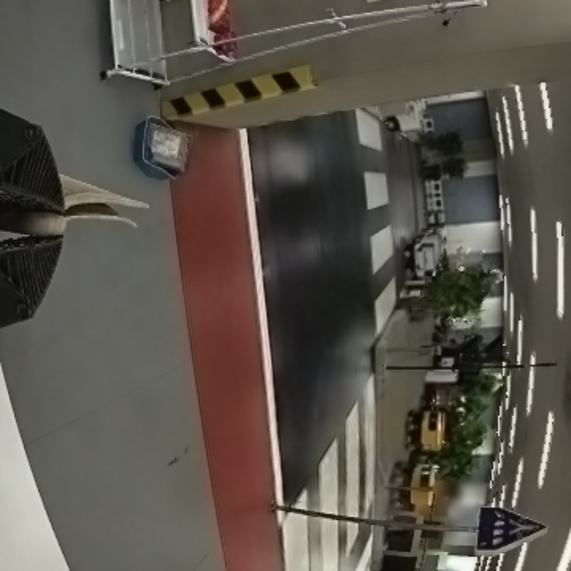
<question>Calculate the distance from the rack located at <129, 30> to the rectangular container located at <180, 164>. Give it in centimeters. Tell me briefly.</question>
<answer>About 68 centimeters.</answer>
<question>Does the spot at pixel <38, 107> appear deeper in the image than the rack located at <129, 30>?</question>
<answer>No.</answer>
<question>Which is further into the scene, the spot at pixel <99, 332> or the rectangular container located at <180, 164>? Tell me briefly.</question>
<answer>It would be the rectangular container located at <180, 164>.</answer>
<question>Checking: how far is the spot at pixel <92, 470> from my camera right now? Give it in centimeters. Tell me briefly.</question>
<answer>I'd say 166 centimeters.</answer>
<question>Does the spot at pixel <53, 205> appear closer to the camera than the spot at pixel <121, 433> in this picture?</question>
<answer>Yes.</answer>
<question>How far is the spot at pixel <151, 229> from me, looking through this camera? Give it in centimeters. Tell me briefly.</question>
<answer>I'd estimate 204 centimeters.</answer>
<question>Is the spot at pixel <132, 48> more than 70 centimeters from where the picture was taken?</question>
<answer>Yes.</answer>
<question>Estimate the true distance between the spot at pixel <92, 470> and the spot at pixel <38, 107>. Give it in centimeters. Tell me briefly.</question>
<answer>Best guess: 145 centimeters.</answer>
